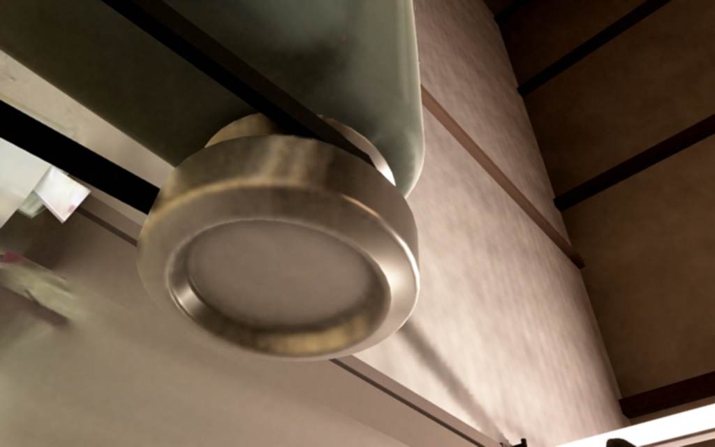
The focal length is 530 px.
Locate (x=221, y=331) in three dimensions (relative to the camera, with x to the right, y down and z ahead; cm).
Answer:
(-4.4, 3.5, 17.3)

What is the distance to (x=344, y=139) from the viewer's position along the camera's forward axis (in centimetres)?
16.4

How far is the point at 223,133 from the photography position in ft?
0.548

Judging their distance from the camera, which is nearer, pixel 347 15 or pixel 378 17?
pixel 347 15

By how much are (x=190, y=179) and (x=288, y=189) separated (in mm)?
27

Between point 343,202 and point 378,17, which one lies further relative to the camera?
point 378,17

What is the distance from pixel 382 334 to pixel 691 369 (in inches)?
67.65

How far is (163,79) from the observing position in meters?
0.171

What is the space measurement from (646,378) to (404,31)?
1.720 m

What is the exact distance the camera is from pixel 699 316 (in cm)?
160.1

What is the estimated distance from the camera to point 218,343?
176 mm

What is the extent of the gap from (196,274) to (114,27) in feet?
0.257

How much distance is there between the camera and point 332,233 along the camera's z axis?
0.135m

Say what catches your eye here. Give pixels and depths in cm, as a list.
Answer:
- sewing machine handwheel (329, 264): 15.5 cm

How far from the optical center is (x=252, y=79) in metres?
0.146

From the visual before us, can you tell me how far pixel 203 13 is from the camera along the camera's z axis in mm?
155

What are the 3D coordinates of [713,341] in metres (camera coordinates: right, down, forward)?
(1.037, 0.345, 1.536)
